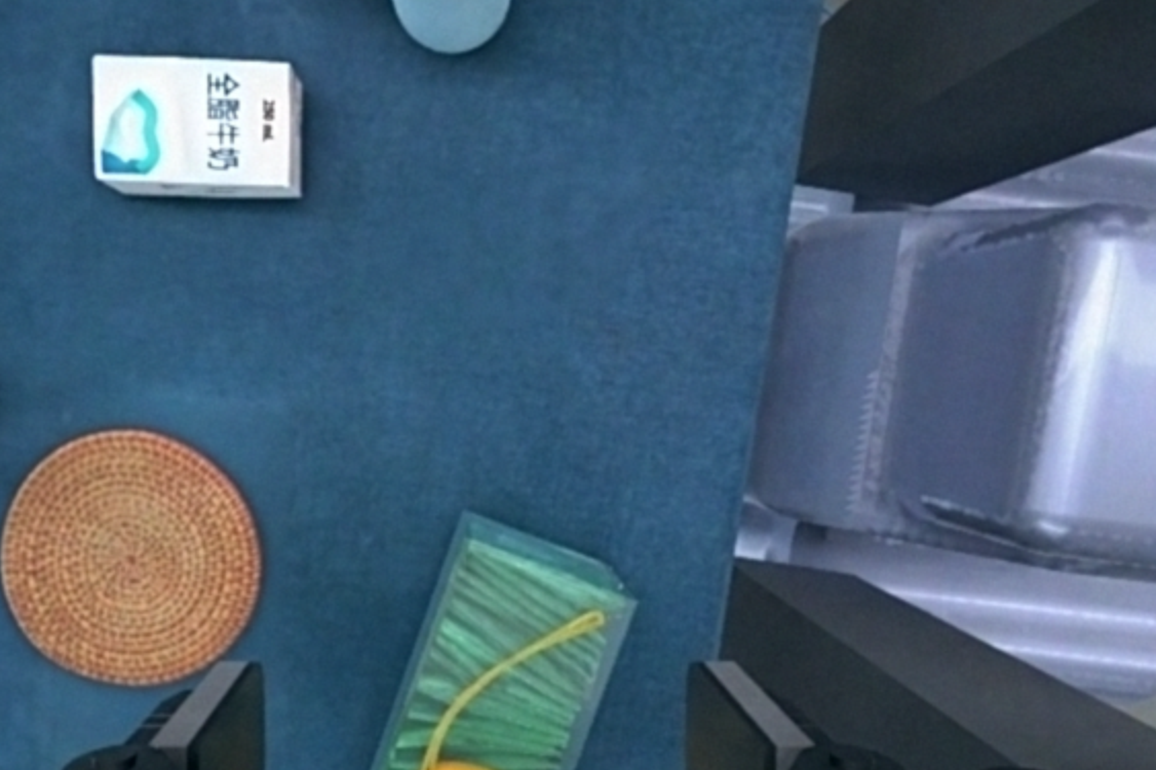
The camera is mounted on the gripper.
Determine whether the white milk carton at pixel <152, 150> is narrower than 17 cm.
yes
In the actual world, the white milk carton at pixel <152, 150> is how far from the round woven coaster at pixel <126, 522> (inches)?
8.4 in
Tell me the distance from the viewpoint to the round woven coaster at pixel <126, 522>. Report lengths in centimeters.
53.2 cm
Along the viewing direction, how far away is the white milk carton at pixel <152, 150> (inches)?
18.7 in
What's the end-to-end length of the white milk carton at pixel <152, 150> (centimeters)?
10.8 cm
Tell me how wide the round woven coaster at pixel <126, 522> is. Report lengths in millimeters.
158 mm
